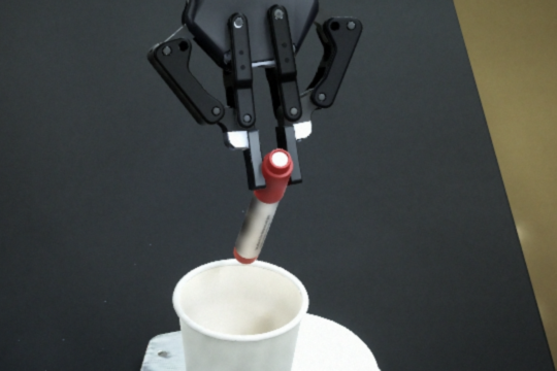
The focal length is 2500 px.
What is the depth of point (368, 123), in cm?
206.3
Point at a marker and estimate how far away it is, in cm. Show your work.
Pixel: (250, 253)
Edges: (241, 225), (267, 234)
Span in pixels = sqrt((267 - 241)^2 + (234 - 225)^2) = 28 px
Actual span: about 1.7 cm
Depth = focal length * actual span / span in pixels = 2500 * 1.7 / 28 = 151.8 cm
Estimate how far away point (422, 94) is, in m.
2.103
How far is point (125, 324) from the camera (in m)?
1.826
